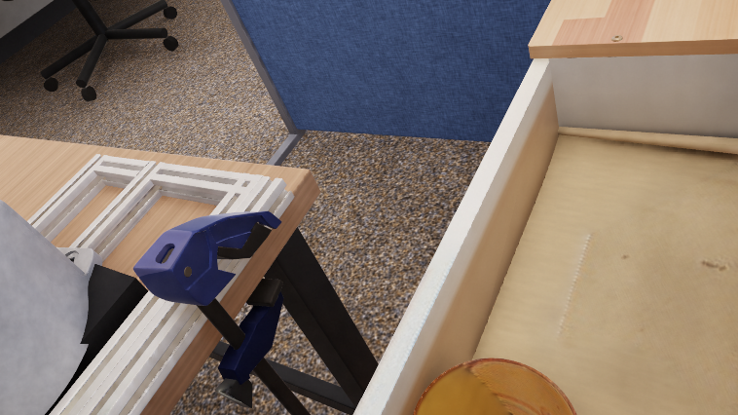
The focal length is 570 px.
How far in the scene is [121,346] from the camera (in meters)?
0.328

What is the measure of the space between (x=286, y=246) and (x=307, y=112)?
35.99 inches

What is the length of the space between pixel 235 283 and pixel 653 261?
0.912ft

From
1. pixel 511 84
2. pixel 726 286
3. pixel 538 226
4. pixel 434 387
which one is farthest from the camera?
pixel 511 84

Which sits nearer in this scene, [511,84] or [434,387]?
[434,387]

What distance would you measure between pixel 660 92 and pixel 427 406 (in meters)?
0.284

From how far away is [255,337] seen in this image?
1.217 ft

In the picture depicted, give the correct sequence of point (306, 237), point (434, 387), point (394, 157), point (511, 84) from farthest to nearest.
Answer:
point (394, 157)
point (306, 237)
point (511, 84)
point (434, 387)

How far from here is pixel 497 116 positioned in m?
1.081

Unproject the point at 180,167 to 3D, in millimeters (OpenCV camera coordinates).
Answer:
(-153, -33, 447)

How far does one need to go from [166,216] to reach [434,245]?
0.667 metres

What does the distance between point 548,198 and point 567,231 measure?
1.40 inches

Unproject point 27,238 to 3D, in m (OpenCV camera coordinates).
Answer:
(-0.207, 0.019, 0.331)

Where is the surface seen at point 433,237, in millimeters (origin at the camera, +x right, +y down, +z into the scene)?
(118, 54, 1058)

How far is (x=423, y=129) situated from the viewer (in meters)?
1.197

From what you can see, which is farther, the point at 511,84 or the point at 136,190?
the point at 511,84

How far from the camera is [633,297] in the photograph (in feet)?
1.237

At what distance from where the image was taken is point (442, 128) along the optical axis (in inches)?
46.02

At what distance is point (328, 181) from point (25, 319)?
978 millimetres

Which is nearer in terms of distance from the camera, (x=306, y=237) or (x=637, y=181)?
(x=637, y=181)

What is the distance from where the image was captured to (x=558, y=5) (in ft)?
1.539

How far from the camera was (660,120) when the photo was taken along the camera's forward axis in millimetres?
442

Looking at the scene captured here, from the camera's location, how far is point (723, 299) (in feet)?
1.186
